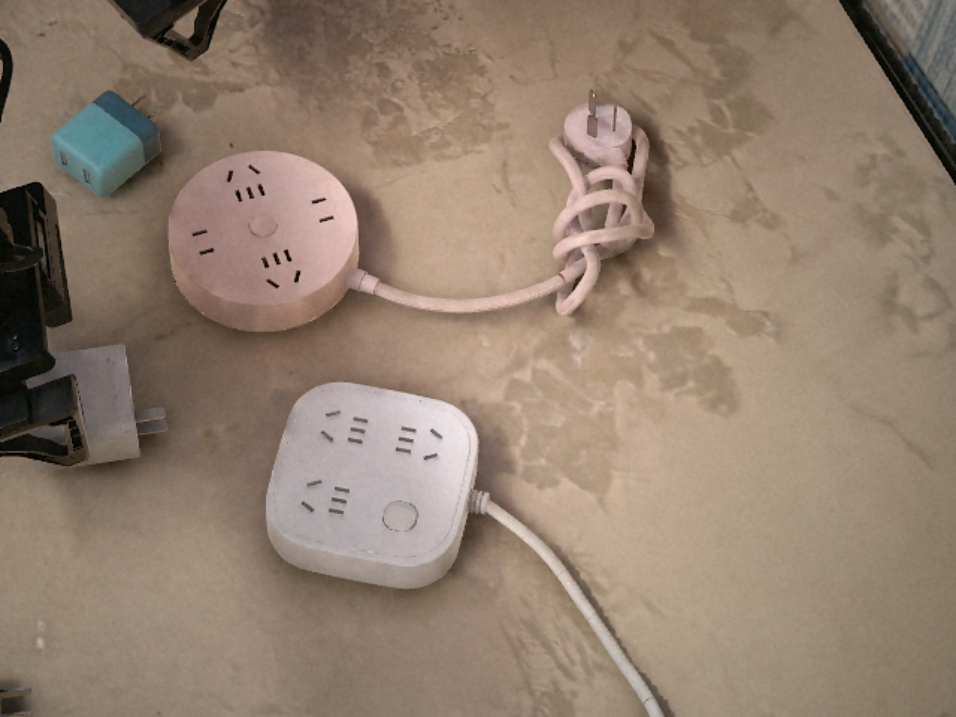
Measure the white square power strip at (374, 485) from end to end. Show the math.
True size ~ 10.8 cm
Opposite edges: (275, 464), (486, 509)
Size in the image = sqrt((486 - 275)**2 + (509 - 464)**2) = 216 px
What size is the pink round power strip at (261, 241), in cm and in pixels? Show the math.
True size ~ 10.3 cm
Opposite edges: (171, 273), (355, 209)
Size in the image = sqrt((355 - 171)**2 + (273 - 209)**2) = 195 px
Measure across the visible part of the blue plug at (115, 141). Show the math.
True size ~ 4.5 cm
Opposite edges: (86, 106), (138, 169)
Size in the image = sqrt((138 - 86)**2 + (169 - 106)**2) = 82 px
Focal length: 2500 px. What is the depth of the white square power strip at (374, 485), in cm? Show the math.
Depth = focal length * true size / size in the image = 2500 * 10.8 / 216 = 125.0 cm
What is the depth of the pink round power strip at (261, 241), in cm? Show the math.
Depth = focal length * true size / size in the image = 2500 * 10.3 / 195 = 132.1 cm
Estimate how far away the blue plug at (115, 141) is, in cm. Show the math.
Depth = focal length * true size / size in the image = 2500 * 4.5 / 82 = 137.2 cm
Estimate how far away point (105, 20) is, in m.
1.437
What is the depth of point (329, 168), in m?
1.385
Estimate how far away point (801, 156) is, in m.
1.402
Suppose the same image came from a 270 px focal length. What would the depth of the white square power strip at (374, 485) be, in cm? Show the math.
Depth = focal length * true size / size in the image = 270 * 10.8 / 216 = 13.5 cm
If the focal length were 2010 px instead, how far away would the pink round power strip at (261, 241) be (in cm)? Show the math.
Depth = focal length * true size / size in the image = 2010 * 10.3 / 195 = 106.2 cm
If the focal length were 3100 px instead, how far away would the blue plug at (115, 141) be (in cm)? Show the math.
Depth = focal length * true size / size in the image = 3100 * 4.5 / 82 = 170.1 cm
